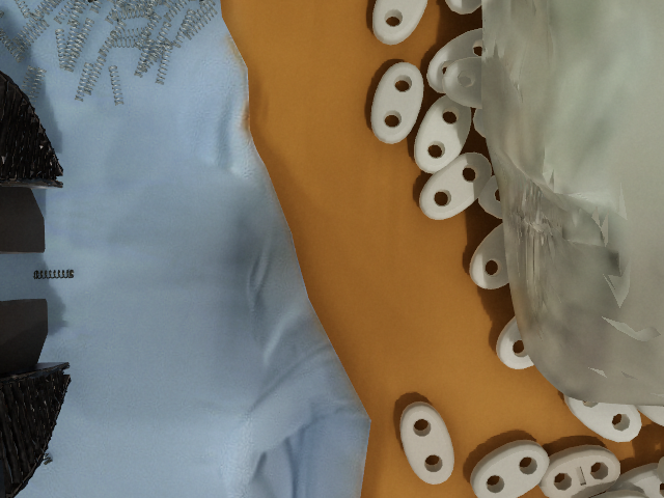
### Which is at a greater distance from the camera, the spot at [536, 100] or the spot at [230, 168]?
the spot at [230, 168]

### From where this photo was taken, how far away is the spot at [58, 191]?
21 cm

### What's the 3D distance the spot at [58, 191] to the spot at [230, 168]?
5 cm

### Which is closest to the camera between the spot at [175, 159] and the spot at [501, 125]?
the spot at [501, 125]

### what depth is the spot at [416, 79] at
20 cm

### From where this photo was taken, how far away is the spot at [80, 76]?
21 cm

